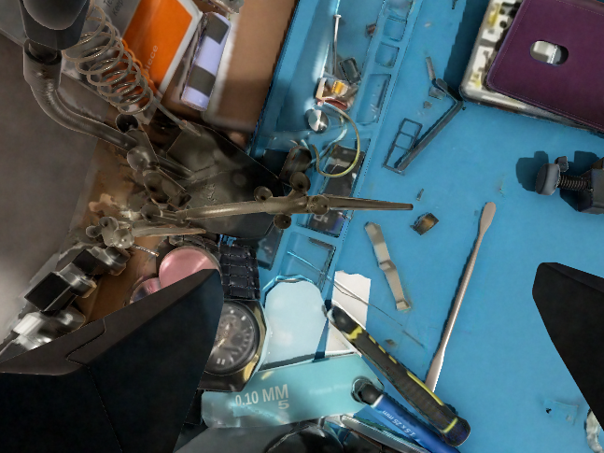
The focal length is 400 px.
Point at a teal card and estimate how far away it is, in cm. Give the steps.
Position in the image: (289, 383)
Endpoints: (200, 408), (378, 379)
Span in pixels = √((378 - 200)² + (408 - 379)²) = 180 px
True span ≈ 12.2 cm
Depth = focal length · true span / span in pixels = 400 · 12.2 / 180 = 27.1 cm
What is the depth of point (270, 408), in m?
0.270
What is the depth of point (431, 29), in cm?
28.3
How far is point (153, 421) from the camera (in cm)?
7.7
